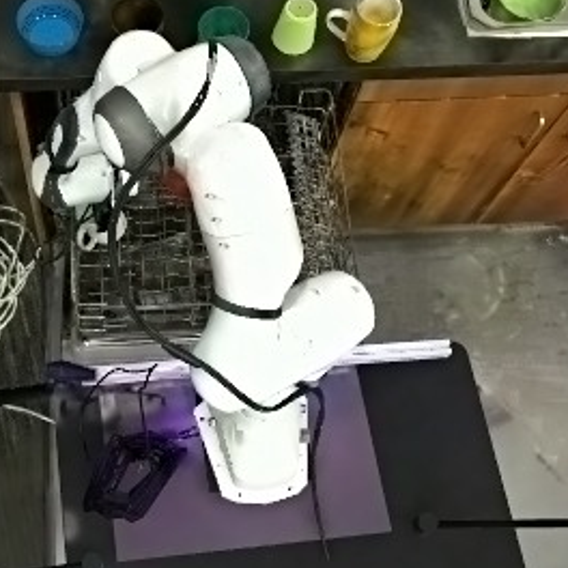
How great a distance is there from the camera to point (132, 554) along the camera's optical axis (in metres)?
1.326

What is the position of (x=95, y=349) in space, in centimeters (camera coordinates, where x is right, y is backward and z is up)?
(-36.5, -162.2, -12.7)

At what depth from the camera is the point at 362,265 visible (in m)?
2.433

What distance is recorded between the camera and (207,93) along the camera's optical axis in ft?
3.100

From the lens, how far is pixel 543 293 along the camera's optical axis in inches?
97.97

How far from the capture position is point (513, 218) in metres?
2.391

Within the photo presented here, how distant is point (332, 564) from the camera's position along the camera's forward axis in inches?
54.62

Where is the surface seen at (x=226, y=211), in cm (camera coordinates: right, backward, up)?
(-6.5, -94.8, 7.9)

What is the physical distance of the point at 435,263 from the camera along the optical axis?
8.109 ft

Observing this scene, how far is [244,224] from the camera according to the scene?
3.137 feet

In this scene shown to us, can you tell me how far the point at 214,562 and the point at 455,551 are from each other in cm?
38.6

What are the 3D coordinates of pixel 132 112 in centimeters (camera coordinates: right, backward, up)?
(-16.8, -92.9, 18.8)

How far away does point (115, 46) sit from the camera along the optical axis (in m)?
1.027
